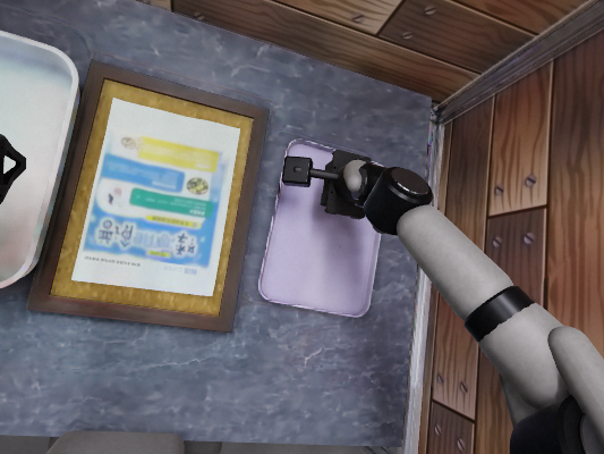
<question>How far off is the cork board near 187,100 from whoever took this picture? Report lengths in inches. Digits only.</question>
<answer>25.7</answer>
<question>How far is point 119,123 from where the picture was taken? Report lengths in inches. Digits only.</question>
<answer>24.3</answer>
<question>Can you tell if point 390,53 is closer to the camera than point 583,353?</question>
<answer>no</answer>
<question>Estimate how far from the lens point 129,10 is. Report lengths in inches. Digits only.</question>
<answer>26.1</answer>
<question>Checking: how far is point 173,240 from my camera right now? Report lengths in inches. Digits only.</question>
<answer>24.4</answer>
<question>What's the distance to point 65,2 from the camera position? Report lengths in inches. Digits only.</question>
<answer>25.0</answer>
<question>How far do you reckon the cork board near 187,100 is from point 390,53? Report lengths in inches. Digits only.</question>
<answer>15.2</answer>
